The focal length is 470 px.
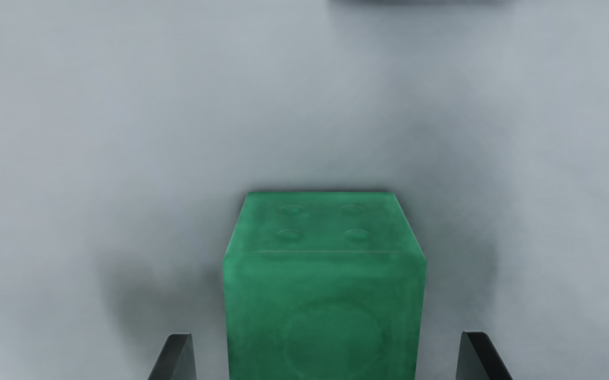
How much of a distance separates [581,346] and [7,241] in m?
0.23

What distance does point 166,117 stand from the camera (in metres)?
0.16

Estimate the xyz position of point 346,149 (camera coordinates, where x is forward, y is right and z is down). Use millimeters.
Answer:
(167, 15, -14)

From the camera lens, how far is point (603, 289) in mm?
185

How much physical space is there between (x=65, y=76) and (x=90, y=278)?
0.08 m

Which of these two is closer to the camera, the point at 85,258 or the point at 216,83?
the point at 216,83

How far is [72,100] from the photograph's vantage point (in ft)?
0.53

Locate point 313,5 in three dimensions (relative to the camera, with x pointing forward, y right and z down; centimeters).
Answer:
(15.0, 0.3, -5.9)

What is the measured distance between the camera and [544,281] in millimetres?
184

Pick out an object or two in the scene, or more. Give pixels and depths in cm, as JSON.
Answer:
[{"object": "green cube", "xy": [339, 258], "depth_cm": 12.2}]

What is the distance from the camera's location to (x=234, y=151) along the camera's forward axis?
0.17m

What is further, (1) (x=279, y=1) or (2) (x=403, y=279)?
(1) (x=279, y=1)

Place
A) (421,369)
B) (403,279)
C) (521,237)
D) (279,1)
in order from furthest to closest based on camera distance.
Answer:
(421,369) → (521,237) → (279,1) → (403,279)

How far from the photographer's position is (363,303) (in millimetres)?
126

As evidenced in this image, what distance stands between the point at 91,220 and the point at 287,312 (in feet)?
0.30

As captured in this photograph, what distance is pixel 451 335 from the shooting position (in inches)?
7.60

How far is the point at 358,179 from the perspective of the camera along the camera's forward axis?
170 millimetres

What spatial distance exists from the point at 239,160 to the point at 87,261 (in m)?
0.07
